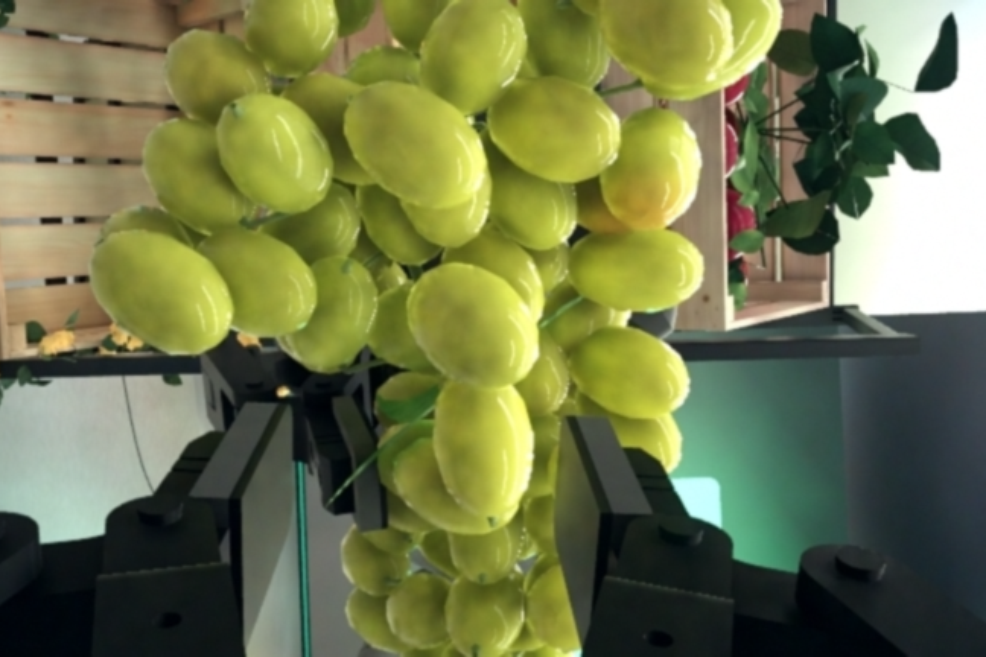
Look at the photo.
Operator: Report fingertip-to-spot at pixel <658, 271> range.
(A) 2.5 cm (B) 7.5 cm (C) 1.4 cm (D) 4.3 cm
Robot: B
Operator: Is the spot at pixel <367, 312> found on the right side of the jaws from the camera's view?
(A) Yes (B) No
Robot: B
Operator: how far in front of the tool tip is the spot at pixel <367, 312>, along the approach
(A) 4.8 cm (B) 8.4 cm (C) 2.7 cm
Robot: A
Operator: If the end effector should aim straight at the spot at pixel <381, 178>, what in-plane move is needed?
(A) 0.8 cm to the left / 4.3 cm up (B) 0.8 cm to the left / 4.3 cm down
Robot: A
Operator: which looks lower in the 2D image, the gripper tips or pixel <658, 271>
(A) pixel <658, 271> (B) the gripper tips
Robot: B
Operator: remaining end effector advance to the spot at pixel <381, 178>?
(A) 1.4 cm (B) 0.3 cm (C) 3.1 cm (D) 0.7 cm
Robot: C
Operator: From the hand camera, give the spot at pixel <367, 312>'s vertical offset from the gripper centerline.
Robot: 1.4 cm up
